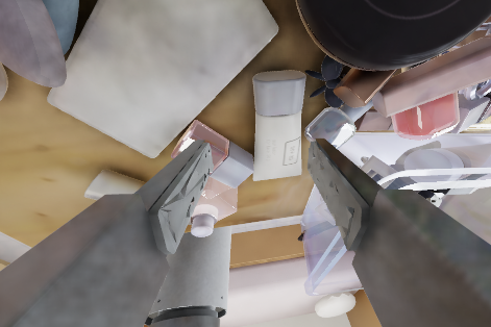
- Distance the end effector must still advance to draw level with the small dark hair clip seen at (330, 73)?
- 49mm.
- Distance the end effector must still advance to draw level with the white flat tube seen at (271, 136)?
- 51mm.
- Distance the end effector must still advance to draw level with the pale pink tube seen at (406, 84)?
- 32mm.
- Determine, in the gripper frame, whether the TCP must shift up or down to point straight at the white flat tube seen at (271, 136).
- Down.
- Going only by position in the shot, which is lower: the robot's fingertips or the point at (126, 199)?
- The point at (126, 199).
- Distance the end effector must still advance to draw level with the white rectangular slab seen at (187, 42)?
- 45mm.
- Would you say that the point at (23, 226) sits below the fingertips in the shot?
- Yes.
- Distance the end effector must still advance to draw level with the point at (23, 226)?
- 63mm.
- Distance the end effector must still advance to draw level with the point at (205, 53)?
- 47mm.
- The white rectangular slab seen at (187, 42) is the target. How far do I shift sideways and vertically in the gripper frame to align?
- Left: 42mm, then up: 51mm.
